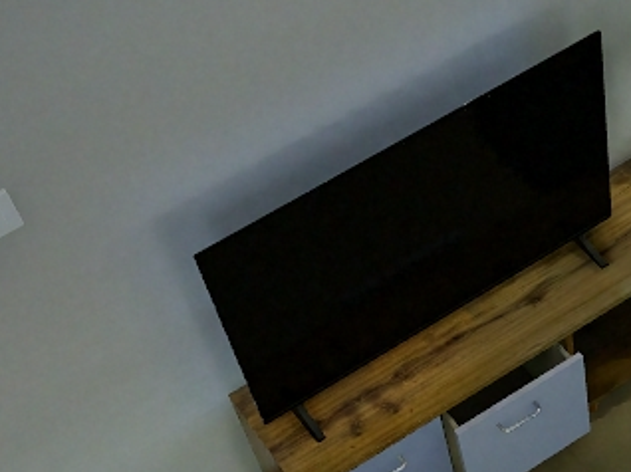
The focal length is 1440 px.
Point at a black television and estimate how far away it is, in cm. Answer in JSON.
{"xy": [477, 191], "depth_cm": 309.1}
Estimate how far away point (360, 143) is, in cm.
303.1
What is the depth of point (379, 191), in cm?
291.0
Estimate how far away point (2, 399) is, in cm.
291.4
